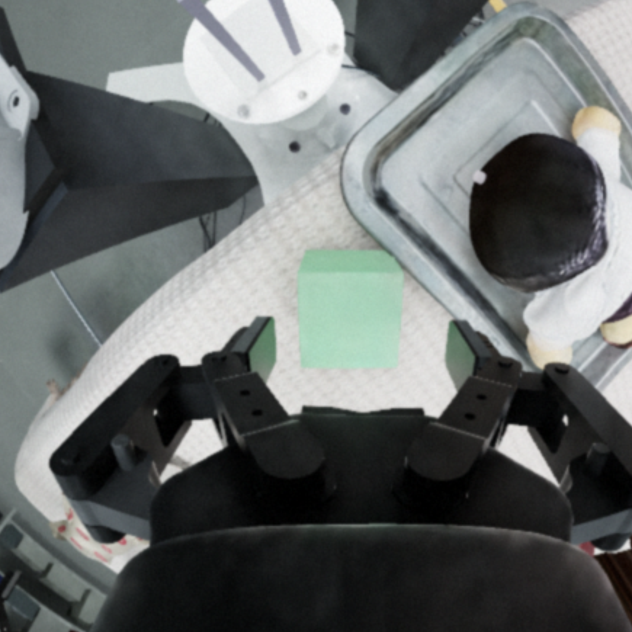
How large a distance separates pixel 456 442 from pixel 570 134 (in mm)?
215

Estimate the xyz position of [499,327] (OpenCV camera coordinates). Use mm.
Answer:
(115, 9, 208)

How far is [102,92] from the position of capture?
0.30 m

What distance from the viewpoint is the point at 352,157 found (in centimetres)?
17.1

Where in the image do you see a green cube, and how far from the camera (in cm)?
(336, 313), 17.0 cm

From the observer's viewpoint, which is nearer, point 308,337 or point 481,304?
point 308,337

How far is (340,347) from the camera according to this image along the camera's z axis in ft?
0.58

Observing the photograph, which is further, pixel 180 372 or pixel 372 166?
pixel 372 166

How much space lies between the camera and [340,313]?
17.0 centimetres

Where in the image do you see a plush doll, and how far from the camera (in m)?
[549,186], 0.123 m

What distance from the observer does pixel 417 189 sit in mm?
190

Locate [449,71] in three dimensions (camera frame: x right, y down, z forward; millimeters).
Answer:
(68, -126, 148)

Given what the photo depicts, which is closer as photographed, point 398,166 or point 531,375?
point 531,375

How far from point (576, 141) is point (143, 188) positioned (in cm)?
38.0

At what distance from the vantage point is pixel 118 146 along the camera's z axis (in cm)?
29.6

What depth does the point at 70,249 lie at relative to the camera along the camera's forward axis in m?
0.31

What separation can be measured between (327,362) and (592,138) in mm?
192

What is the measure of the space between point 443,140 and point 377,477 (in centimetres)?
18.2

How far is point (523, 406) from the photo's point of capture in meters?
0.10
